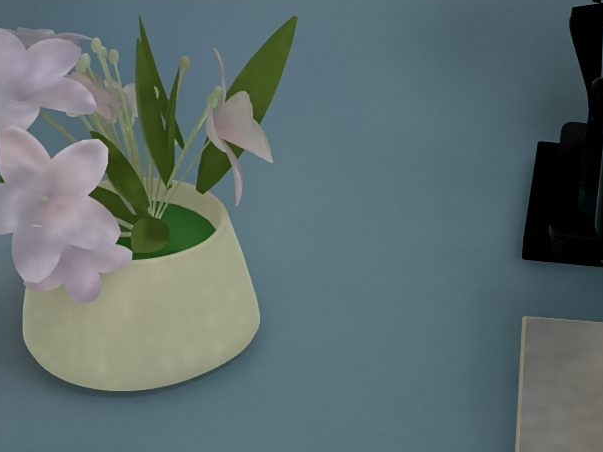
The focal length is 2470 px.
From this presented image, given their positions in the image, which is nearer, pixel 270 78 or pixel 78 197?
pixel 78 197

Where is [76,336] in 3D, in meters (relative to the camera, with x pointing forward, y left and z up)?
(1.300, 0.119, -0.058)

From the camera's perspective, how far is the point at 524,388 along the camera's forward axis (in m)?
1.260

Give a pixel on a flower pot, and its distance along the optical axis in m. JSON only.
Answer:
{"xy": [148, 260], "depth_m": 1.281}

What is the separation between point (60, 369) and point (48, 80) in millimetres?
158

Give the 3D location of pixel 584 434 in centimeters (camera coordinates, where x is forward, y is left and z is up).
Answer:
(122.8, -14.0, -10.3)

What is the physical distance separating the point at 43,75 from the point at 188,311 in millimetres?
146

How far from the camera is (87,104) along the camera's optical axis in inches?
49.58

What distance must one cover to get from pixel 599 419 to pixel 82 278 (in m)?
0.273

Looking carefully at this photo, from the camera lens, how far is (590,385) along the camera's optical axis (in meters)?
1.263

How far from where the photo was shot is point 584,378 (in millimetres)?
1268

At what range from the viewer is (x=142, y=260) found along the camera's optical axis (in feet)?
4.202

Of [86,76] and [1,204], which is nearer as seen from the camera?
[1,204]

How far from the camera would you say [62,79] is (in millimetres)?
1268

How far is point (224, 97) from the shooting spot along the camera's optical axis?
1308 mm

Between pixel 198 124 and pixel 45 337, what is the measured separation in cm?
14.1

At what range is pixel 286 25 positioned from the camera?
1.377 metres
